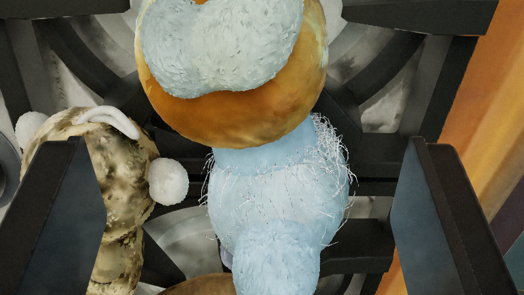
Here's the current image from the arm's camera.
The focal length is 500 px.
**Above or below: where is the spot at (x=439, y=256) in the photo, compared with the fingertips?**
below

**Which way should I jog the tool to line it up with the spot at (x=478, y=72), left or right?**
right

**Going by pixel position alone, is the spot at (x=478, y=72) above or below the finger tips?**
above

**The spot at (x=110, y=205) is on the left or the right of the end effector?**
left

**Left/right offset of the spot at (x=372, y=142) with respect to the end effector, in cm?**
right: 4.2

